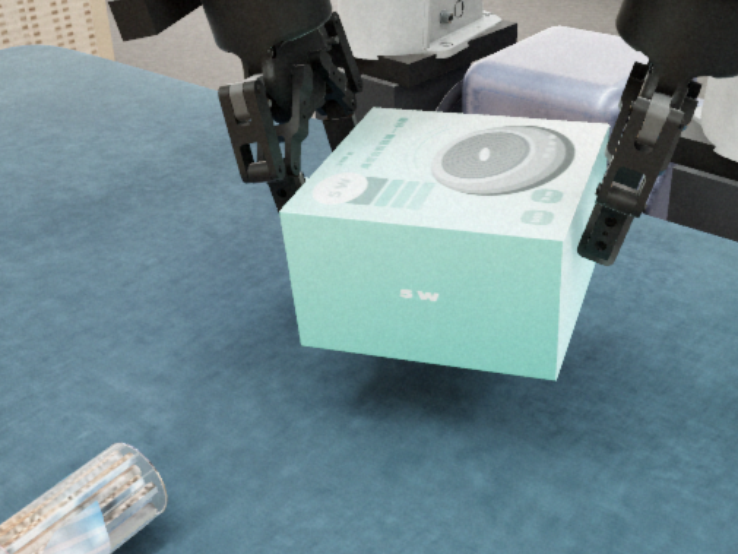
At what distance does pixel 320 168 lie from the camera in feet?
2.08

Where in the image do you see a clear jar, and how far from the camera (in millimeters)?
[89, 518], 534 millimeters

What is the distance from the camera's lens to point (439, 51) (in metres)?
1.21

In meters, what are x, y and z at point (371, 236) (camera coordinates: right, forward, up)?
(0.002, 0.575, 0.023)

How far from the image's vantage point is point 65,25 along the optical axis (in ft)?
6.03

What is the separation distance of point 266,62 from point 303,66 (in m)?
0.03

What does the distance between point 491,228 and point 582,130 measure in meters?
0.14

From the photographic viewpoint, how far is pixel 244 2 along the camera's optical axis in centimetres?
59.3

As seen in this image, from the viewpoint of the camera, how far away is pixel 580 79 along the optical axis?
1105 mm

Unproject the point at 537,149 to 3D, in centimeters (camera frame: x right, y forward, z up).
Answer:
(10.3, 63.8, 7.8)

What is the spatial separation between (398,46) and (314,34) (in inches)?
22.28

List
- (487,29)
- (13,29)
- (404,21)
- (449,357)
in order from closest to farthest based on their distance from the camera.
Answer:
(449,357) < (404,21) < (487,29) < (13,29)

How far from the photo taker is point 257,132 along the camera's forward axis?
0.59 metres

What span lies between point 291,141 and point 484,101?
22.96 inches

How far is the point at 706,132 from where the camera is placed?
969 millimetres

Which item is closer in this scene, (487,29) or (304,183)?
(304,183)

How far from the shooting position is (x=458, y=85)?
1.21 metres

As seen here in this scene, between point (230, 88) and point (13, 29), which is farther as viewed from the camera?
point (13, 29)
